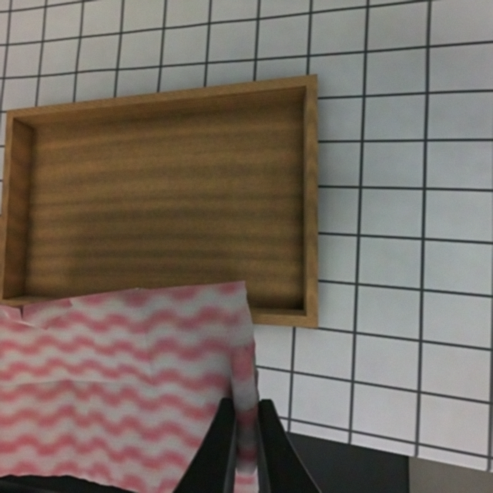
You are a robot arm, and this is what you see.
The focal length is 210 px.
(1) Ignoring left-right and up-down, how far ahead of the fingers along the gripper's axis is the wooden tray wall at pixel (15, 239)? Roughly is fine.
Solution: 12 centimetres
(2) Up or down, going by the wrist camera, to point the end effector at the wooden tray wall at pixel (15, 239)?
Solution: up
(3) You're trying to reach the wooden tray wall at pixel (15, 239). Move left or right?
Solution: left
